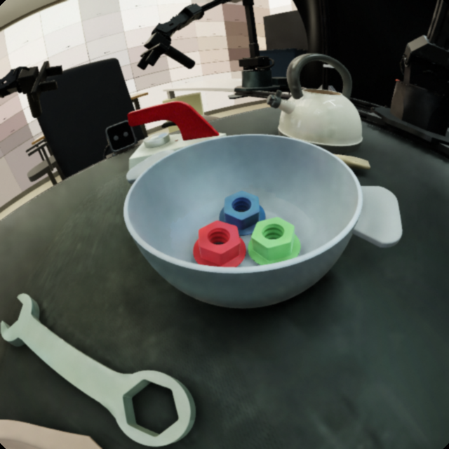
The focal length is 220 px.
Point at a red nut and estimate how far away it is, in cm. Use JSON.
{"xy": [229, 233], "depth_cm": 12.7}
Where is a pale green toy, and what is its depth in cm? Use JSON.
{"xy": [85, 375], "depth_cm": 7.3}
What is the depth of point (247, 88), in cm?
60.2
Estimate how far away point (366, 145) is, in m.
0.25
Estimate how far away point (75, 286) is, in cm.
12.9
